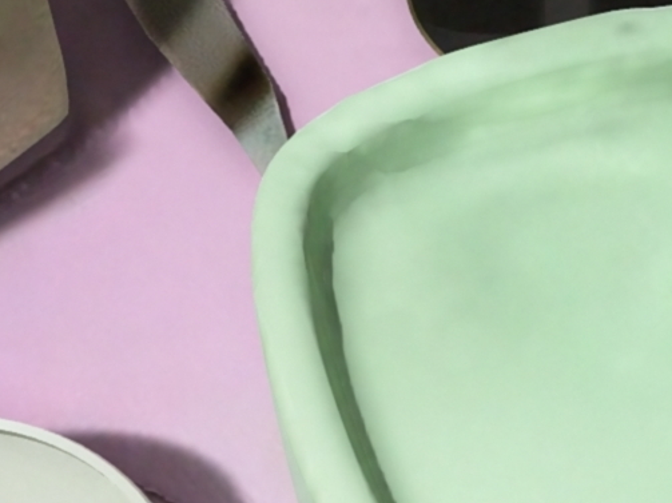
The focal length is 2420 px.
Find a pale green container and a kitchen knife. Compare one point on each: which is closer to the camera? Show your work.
Pale green container: at (529, 407), depth ≈ 27.7 cm
Kitchen knife: at (182, 35), depth ≈ 40.3 cm
Comparison: 27.7 < 40.3
Closer to the camera: pale green container
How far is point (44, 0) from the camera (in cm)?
37.8
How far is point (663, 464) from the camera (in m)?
0.273
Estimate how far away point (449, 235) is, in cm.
28.8
